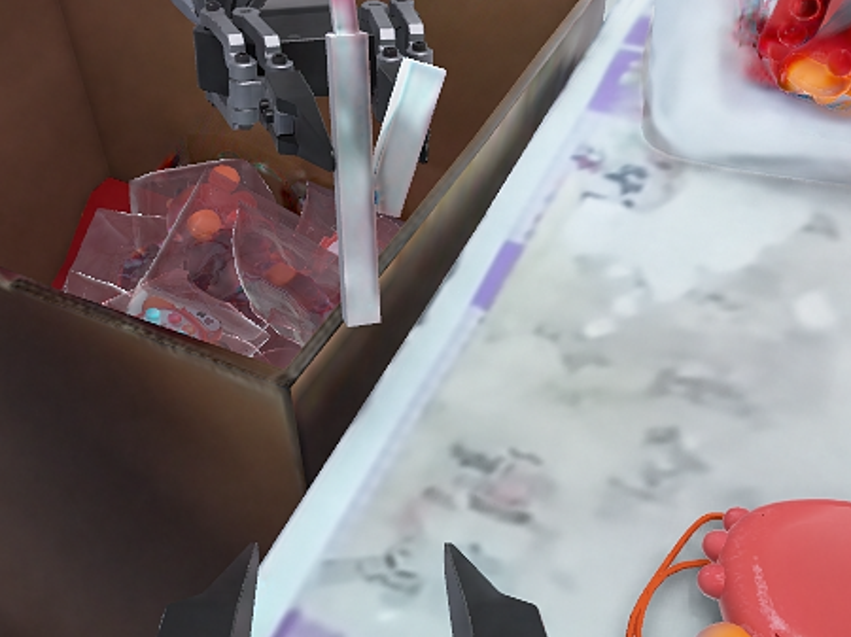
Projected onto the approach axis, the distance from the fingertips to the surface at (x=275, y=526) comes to twelve inches.
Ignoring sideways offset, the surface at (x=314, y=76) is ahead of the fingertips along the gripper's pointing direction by eight inches.
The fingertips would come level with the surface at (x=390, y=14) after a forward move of nine inches.
